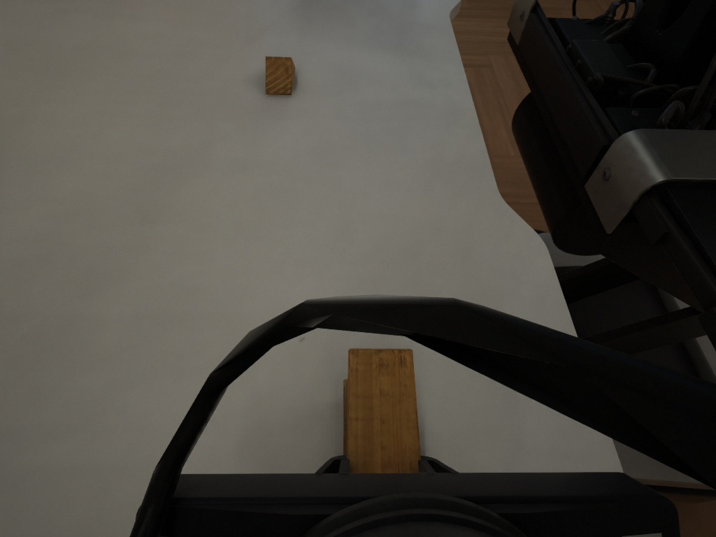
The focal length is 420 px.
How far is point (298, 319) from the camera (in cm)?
7.1
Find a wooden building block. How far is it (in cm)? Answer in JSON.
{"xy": [279, 76], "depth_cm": 40.0}
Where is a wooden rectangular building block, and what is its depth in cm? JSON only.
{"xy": [383, 438], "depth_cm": 17.1}
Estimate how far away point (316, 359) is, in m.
0.249
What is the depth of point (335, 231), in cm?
30.7
